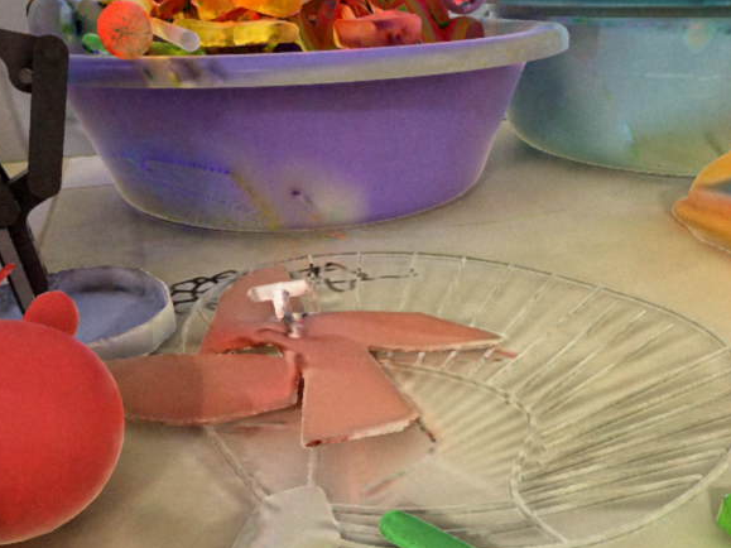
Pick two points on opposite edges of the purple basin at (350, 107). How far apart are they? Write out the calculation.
Real size ≈ 25.1 cm
Edges: (96, 152), (506, 111)
Size in the image = sqrt((506 - 96)^2 + (152 - 111)^2) = 412 px
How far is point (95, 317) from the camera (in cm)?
29.8
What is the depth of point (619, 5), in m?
0.406
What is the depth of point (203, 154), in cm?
36.1
